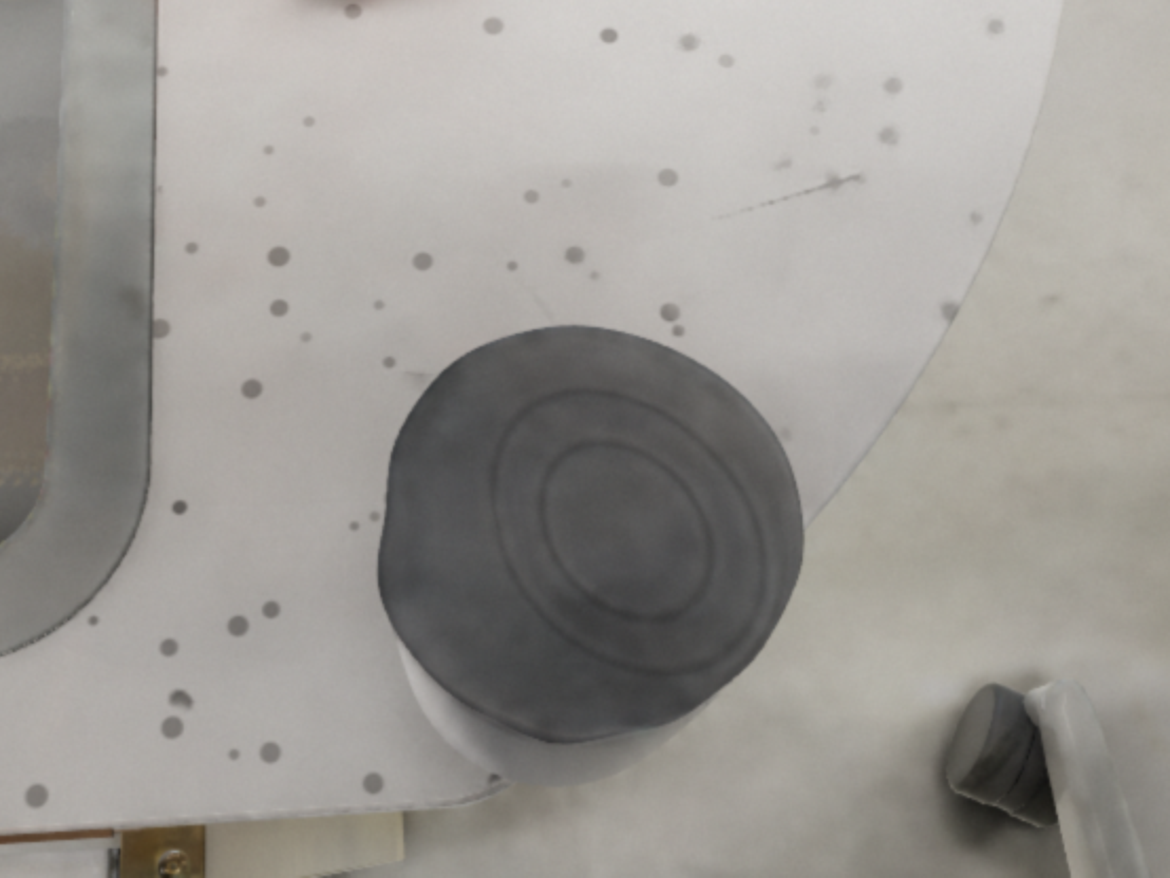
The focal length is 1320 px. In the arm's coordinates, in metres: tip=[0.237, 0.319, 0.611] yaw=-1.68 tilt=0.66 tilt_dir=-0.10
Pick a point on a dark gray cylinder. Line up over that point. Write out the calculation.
Dark gray cylinder: pixel (564, 454)
Where the gripper would land: (499, 848)
Gap right in the image ≈ -0.003 m
Gap up in the image ≈ 0.032 m
Image right, in the arm's axes = (cos(yaw), sin(yaw)) = (cos(-1.68), sin(-1.68)) = (-0.109, -0.994)
Image up, in the arm's axes = (-sin(yaw), cos(yaw)) = (0.994, -0.109)
Move = gap right · image right + gap up · image up = -0.003 · (-0.109, -0.994) + 0.032 · (0.994, -0.109) = (0.032, -0.001) m
Goal = tip + move = (0.237, 0.319) + (0.032, -0.001) = (0.269, 0.318) m
Length of the move = √(0.032² + (-0.001)²) = 0.032 m
Already lined up (within 0.02 m)? 0.032 ≥ 0.02, so no
